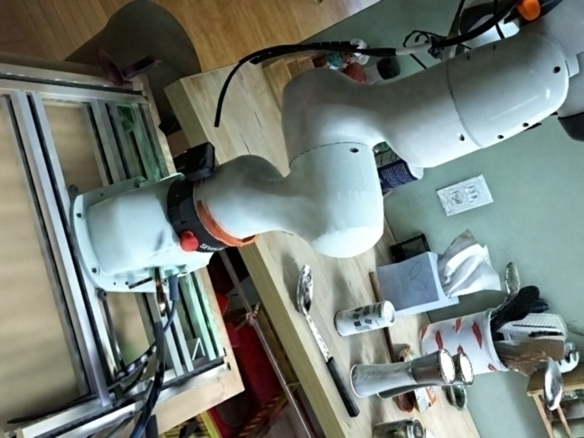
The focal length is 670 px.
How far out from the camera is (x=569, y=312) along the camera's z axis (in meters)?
1.512

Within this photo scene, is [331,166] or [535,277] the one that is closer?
[331,166]

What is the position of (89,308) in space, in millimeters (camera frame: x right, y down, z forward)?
(-275, 121, 909)

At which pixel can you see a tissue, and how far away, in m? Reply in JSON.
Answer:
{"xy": [480, 258], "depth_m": 1.434}

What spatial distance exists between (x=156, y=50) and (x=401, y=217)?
0.705m

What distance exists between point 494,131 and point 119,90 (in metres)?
0.635

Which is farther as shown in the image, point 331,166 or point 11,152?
point 11,152

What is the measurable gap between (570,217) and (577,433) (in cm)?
50.4

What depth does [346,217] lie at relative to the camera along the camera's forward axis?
2.618ft

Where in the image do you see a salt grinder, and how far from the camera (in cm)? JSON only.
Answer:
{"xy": [385, 377], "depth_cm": 125.5}

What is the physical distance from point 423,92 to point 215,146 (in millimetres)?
497

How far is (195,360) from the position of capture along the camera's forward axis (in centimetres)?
103.9

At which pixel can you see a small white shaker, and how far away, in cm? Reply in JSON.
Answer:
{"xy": [364, 319], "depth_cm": 126.4}

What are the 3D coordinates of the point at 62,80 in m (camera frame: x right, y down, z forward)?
(-0.343, -0.206, 0.999)

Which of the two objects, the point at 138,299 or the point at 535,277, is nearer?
the point at 138,299

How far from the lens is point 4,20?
2.027 m

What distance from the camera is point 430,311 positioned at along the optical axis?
166.5cm

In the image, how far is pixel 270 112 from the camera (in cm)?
133.5

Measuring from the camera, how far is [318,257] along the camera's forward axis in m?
1.326

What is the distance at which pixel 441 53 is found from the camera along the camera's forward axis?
1223 millimetres
